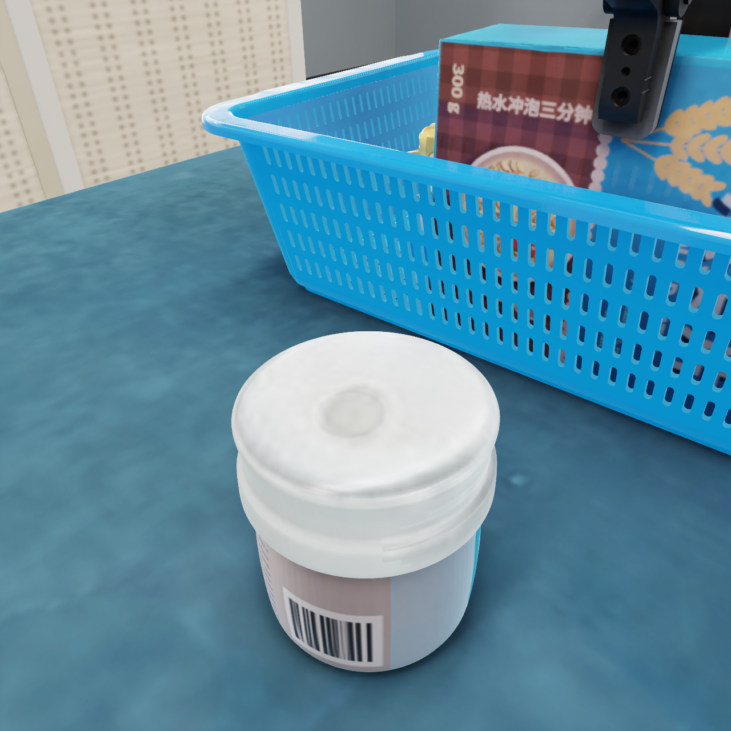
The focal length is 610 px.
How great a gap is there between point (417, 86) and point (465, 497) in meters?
0.372

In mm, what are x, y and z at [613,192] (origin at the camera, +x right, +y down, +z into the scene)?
(99, -69, 243)

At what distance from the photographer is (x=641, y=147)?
22.9 cm

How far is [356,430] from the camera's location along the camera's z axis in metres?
0.147

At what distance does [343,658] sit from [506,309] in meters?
0.162

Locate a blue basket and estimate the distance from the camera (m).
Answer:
(338, 206), 0.298 m

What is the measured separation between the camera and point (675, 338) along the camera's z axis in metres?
0.227

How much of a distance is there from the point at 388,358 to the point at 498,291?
114 millimetres

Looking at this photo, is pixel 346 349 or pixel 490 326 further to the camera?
pixel 490 326

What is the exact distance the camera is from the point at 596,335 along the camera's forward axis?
0.823ft

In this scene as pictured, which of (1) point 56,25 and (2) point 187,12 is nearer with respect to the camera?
(1) point 56,25

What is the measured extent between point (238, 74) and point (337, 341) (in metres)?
1.048

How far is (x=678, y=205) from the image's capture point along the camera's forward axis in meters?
0.230

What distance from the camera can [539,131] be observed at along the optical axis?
0.250 metres

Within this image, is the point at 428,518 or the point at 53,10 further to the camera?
the point at 53,10

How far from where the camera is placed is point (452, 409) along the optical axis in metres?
0.153

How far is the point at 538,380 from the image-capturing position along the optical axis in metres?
0.296

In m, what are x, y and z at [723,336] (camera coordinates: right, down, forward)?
(0.126, -0.010, 0.214)
